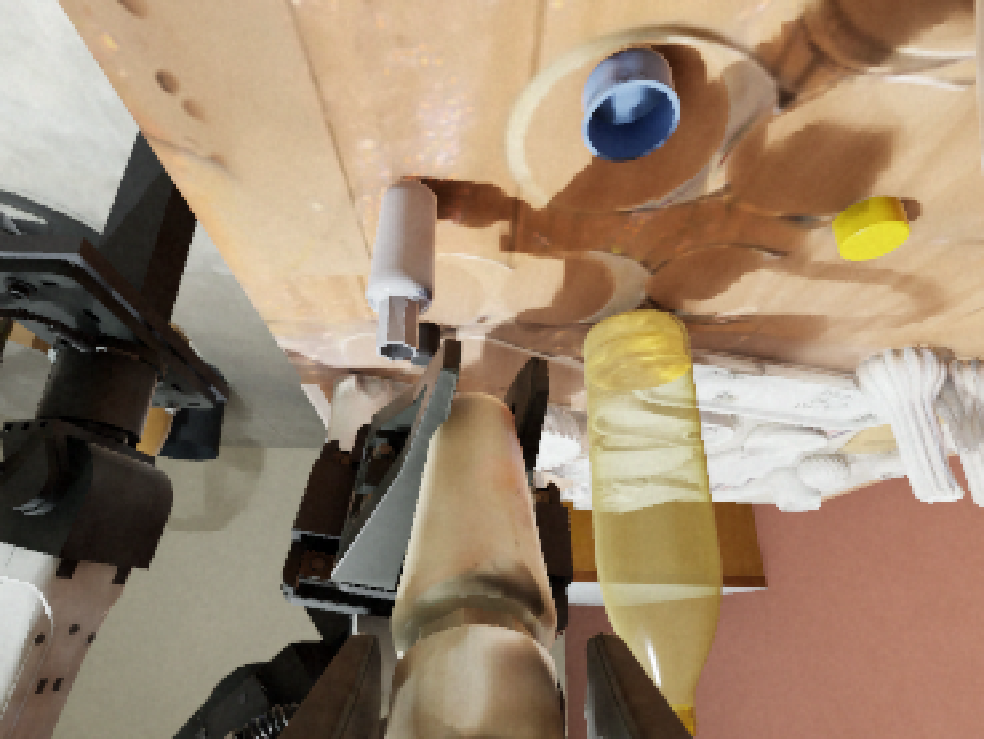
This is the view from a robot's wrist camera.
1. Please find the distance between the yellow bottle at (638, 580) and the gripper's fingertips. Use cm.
approx. 21.3 cm
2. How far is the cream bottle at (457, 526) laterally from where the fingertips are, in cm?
0.5 cm to the left
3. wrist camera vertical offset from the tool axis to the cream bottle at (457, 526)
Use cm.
1.3 cm up
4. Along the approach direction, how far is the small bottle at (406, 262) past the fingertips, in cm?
approx. 16.5 cm
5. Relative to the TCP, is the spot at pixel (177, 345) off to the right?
no
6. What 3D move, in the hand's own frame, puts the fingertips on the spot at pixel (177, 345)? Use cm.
22.3 cm to the left, 6.8 cm down, 30.7 cm forward
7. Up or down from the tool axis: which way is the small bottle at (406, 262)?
up
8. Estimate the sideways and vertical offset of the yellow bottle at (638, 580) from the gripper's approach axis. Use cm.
8.5 cm to the right, 13.1 cm down
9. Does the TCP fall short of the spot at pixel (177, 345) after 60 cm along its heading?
no
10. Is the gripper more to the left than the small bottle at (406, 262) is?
no
